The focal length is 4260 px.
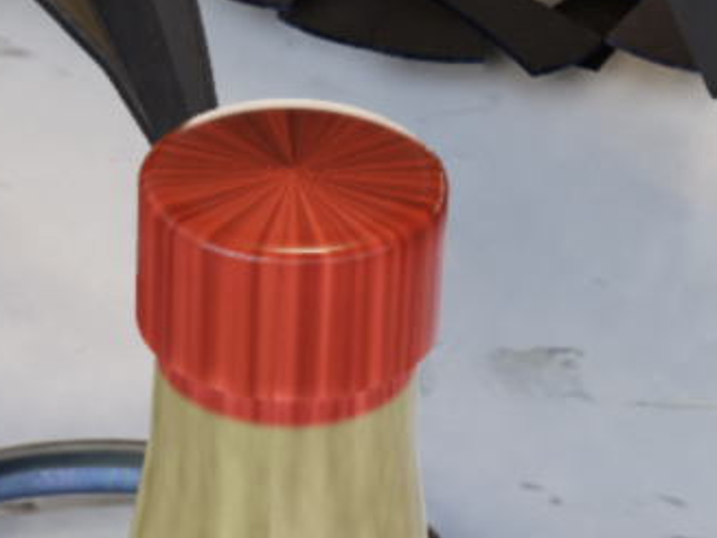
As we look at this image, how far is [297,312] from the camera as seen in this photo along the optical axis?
38.7 centimetres

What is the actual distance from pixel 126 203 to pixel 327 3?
0.274ft

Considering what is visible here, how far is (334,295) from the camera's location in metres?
0.386

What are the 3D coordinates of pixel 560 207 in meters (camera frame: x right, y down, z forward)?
(0.038, -0.012, 0.810)

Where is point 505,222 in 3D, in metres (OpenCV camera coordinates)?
(0.028, -0.009, 0.804)

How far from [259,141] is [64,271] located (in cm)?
38.8

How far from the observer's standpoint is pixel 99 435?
741 mm

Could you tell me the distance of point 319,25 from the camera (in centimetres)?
85.9

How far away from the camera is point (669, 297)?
2.575ft

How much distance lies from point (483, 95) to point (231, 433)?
17.73 inches

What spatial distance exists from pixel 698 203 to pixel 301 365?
430mm

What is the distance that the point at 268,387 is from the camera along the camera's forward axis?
391 mm

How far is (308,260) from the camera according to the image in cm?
38.4

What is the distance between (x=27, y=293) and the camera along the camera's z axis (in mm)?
778

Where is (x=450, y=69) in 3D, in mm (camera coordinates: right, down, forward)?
(18, -40, 852)

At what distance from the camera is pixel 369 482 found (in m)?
0.403
